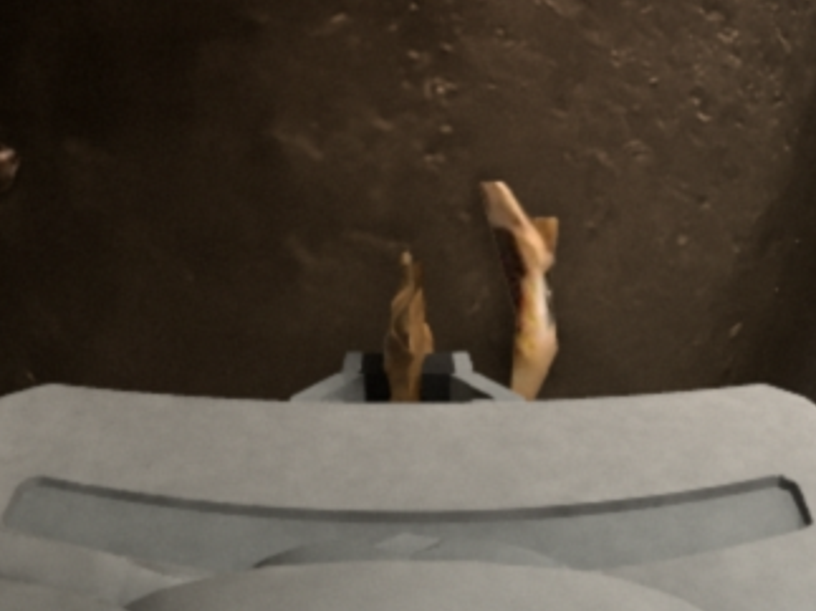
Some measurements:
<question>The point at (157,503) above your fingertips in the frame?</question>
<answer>no</answer>
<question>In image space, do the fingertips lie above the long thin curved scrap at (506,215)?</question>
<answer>no</answer>
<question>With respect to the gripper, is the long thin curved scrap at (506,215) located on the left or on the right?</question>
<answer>right</answer>
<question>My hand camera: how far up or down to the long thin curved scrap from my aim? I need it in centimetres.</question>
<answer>3.9 up</answer>
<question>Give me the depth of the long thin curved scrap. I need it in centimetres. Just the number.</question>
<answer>21.9</answer>
